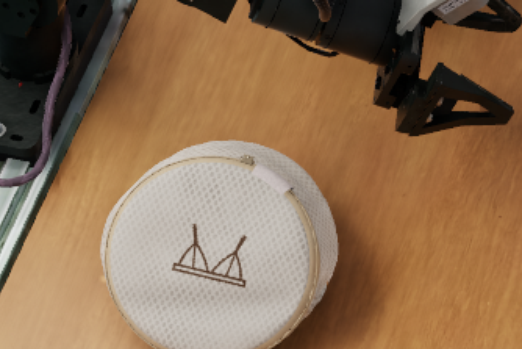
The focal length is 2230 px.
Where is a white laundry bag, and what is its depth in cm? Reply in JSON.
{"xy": [269, 244], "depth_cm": 162.8}
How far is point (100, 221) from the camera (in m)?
1.76
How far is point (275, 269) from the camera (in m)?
1.63
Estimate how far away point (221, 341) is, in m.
1.64
